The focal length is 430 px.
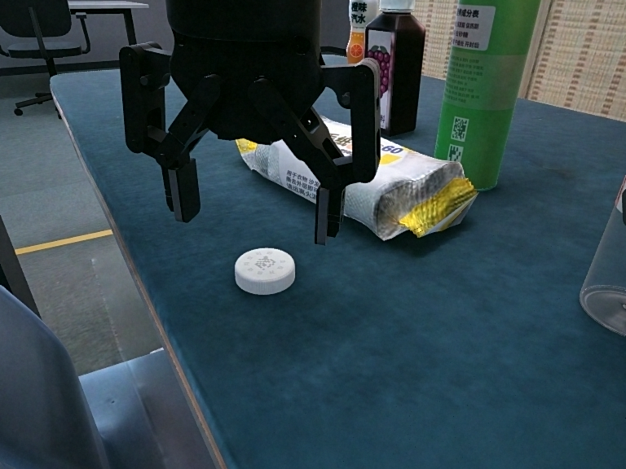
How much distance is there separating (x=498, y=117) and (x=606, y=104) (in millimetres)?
576

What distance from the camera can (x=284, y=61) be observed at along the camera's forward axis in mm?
208

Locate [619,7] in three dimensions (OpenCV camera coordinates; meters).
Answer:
(0.525, -0.388, 0.731)

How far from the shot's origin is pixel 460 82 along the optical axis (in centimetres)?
37.8

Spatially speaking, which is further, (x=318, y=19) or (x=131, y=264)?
(x=131, y=264)

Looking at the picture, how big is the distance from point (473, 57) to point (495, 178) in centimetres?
12.1

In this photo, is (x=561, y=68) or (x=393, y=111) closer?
(x=393, y=111)

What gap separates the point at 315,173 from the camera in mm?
232

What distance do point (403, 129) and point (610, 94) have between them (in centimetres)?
49.1

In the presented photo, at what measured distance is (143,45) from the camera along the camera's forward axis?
0.763 ft

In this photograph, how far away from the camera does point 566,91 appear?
2.738 feet

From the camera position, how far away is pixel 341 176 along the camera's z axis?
0.231 metres

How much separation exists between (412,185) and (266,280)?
0.140 meters

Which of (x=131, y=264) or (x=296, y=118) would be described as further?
(x=131, y=264)

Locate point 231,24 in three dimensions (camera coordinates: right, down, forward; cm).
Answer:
(-3.4, -8.9, 18.1)

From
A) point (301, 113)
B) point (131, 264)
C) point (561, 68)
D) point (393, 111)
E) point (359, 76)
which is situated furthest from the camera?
point (561, 68)

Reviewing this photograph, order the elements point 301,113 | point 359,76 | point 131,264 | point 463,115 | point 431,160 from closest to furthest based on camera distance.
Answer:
point 359,76
point 301,113
point 131,264
point 431,160
point 463,115

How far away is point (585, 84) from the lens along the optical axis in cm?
80.7

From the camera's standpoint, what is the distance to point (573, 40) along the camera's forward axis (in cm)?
79.8

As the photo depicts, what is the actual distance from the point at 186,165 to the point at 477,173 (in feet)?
0.907

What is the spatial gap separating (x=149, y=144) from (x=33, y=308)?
1.792ft

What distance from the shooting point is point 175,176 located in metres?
0.256

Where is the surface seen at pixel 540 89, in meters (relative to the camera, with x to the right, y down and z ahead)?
(0.463, -0.296, 0.868)
